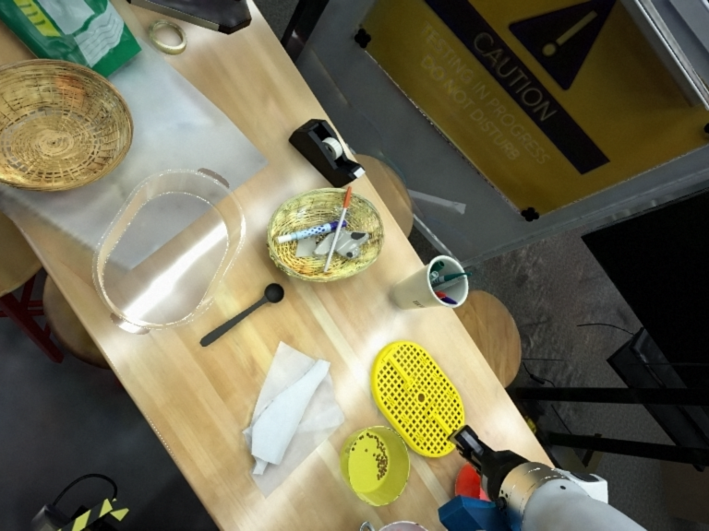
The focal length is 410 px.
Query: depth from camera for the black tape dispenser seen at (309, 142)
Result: The depth is 30.3 in.
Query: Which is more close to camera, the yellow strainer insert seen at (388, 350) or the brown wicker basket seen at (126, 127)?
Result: The brown wicker basket is the nearer one.
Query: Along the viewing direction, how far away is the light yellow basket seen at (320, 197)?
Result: The light yellow basket seen at (320, 197) sits about 29.8 in away.
